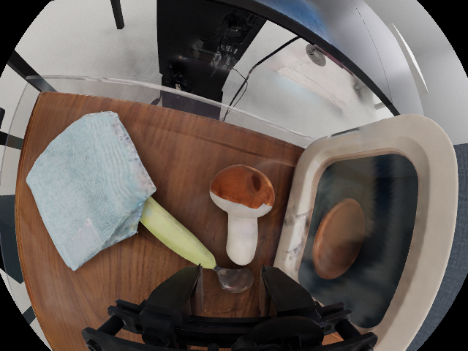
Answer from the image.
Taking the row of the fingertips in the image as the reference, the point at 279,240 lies above it.
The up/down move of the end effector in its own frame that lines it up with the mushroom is 6 cm up.
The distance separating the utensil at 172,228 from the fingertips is 6 cm.
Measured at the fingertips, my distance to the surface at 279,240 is 9 cm.
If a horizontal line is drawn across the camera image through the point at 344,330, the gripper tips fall above it.
